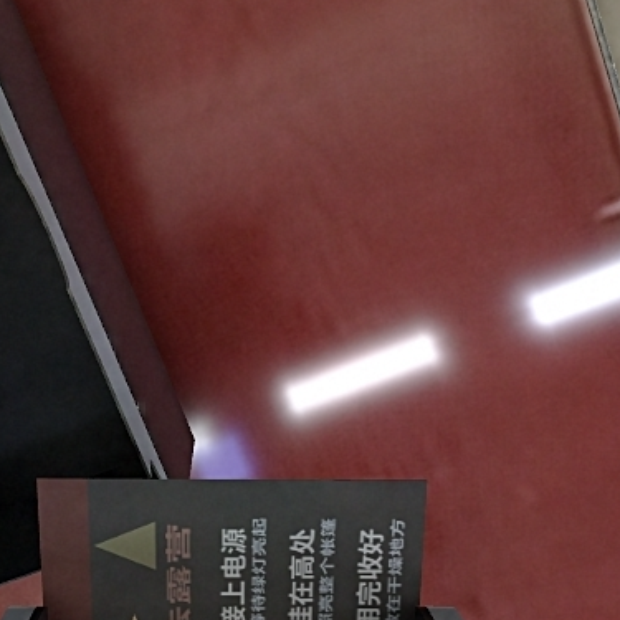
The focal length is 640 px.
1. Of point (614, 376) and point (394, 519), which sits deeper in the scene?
point (614, 376)
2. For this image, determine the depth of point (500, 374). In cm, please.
around 27.0 cm
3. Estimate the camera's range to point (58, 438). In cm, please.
around 24.9 cm
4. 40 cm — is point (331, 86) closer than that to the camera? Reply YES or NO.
YES
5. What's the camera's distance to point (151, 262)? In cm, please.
around 24.5 cm
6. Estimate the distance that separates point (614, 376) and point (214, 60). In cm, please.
around 20.0 cm
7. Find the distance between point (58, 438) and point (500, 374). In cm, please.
around 18.0 cm
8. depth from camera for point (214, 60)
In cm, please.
around 23.8 cm
